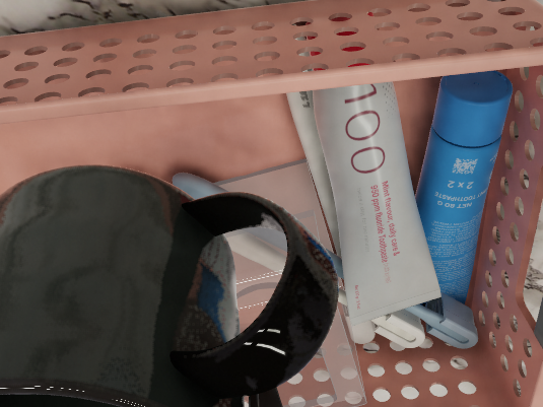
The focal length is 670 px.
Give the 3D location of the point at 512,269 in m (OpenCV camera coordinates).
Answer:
(0.113, 0.031, 0.321)

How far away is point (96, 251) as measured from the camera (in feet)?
0.52

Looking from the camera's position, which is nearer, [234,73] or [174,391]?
[174,391]

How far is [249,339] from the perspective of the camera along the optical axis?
129 mm

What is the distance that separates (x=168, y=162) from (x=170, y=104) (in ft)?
0.37

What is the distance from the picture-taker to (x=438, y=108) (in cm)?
29.0

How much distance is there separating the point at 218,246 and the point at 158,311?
0.155 feet

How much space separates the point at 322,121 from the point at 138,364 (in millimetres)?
172

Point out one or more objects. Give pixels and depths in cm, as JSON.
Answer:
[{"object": "white toothbrush head cover", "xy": [402, 320], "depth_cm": 35.7}, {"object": "blue toothbrush head cover", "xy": [455, 309], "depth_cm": 37.0}, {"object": "white toothpaste tube", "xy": [387, 203], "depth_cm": 30.1}]

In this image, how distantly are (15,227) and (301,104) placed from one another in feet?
0.52

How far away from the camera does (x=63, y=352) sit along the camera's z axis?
0.425 feet

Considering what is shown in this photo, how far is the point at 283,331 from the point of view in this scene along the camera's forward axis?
0.13 m

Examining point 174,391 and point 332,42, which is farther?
point 332,42

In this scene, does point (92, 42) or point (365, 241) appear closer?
point (92, 42)

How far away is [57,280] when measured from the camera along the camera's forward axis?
147mm

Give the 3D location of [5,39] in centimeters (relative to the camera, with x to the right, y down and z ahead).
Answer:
(-10.9, -6.7, 27.4)

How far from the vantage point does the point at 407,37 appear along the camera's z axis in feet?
0.78

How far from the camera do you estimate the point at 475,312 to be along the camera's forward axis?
1.249 ft
